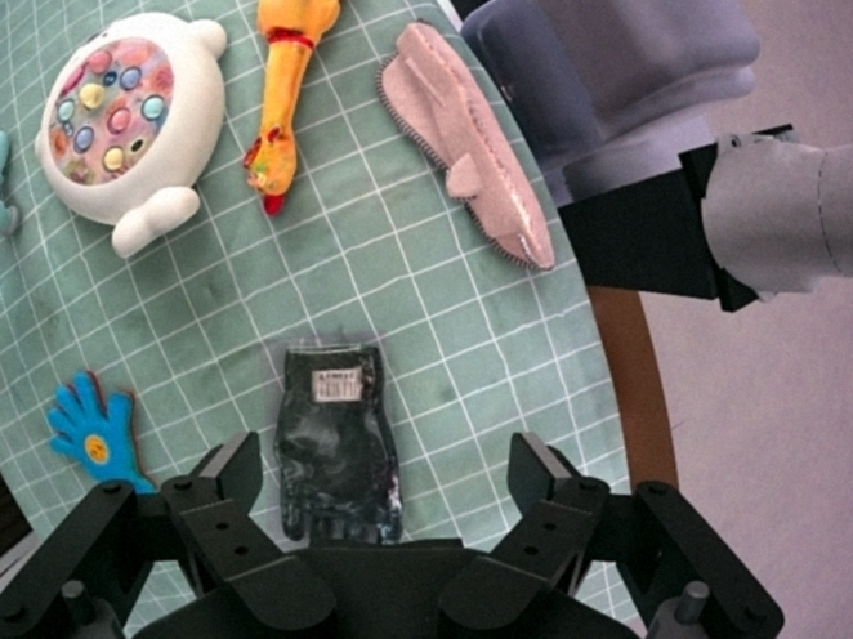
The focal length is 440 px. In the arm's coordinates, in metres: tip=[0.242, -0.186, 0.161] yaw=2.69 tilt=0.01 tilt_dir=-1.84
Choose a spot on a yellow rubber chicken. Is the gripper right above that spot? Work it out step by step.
Yellow rubber chicken: pixel (284, 13)
Spot straight below the gripper: (385, 346)
Gap right in the picture ≈ -0.083 m
Gap up in the picture ≈ 0.279 m
Picture right, in the arm's axes = (cos(yaw), sin(yaw)) = (cos(2.69), sin(2.69)) = (-0.900, 0.436)
Picture up, in the arm's axes = (-sin(yaw), cos(yaw)) = (-0.436, -0.900)
Move = gap right · picture right + gap up · picture up = -0.083 · (-0.900, 0.436) + 0.279 · (-0.436, -0.900) = (-0.047, -0.287) m
New position = tip + move = (0.242, -0.186) + (-0.047, -0.287) = (0.195, -0.473) m
Distance to move = √((-0.047)² + (-0.287)²) = 0.291 m
Lined up (within 0.02 m)? 0.291 ≥ 0.02, so no
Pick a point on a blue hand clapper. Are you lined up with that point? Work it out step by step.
Blue hand clapper: pixel (103, 442)
Spot straight below the gripper: (385, 346)
Gap right in the picture ≈ -0.286 m
Gap up in the picture ≈ -0.099 m
Picture right, in the arm's axes = (cos(yaw), sin(yaw)) = (cos(2.69), sin(2.69)) = (-0.900, 0.436)
Picture up, in the arm's axes = (-sin(yaw), cos(yaw)) = (-0.436, -0.900)
Move = gap right · picture right + gap up · picture up = -0.286 · (-0.900, 0.436) + (-0.099) · (-0.436, -0.900) = (0.301, -0.036) m
New position = tip + move = (0.242, -0.186) + (0.301, -0.036) = (0.543, -0.222) m
Distance to move = √(0.301² + (-0.036)²) = 0.303 m
Lined up (within 0.02 m)? 0.303 ≥ 0.02, so no
